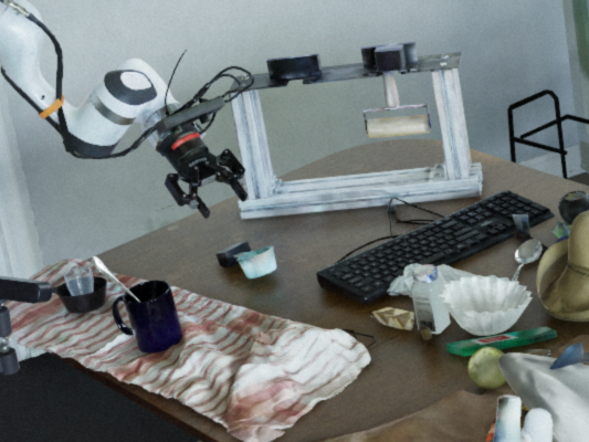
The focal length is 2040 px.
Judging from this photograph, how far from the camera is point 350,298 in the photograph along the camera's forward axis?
351.6 cm

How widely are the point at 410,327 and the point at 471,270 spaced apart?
0.232m

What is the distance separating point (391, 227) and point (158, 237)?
1.533ft

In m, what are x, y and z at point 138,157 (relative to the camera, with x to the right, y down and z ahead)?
(-0.410, -0.167, 5.357)

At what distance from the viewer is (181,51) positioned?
532.3 centimetres

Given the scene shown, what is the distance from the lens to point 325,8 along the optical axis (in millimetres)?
5472

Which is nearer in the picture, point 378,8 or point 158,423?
point 158,423

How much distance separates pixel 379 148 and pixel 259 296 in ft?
2.196

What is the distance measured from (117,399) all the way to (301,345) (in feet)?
5.964

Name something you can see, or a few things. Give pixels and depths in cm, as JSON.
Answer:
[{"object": "frame stand", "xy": [317, 193], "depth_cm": 388.6}, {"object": "dark mug", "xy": [145, 322], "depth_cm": 341.0}, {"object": "black keyboard", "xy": [488, 221], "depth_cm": 369.0}, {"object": "white fluted container", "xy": [472, 305], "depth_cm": 337.0}, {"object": "beige faceted block", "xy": [388, 314], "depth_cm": 339.1}, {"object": "roller", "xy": [418, 124], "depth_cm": 379.9}]

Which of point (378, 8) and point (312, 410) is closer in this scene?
point (312, 410)

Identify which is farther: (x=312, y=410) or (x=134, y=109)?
(x=134, y=109)

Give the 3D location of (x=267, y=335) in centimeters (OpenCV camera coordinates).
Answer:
(-4.4, 18.9, 336.2)

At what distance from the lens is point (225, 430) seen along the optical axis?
10.383 ft

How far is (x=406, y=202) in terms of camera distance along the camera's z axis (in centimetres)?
386.0

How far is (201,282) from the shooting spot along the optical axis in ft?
12.128

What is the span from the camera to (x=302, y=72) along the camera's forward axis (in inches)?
150.53

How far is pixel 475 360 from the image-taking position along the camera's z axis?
311.6cm
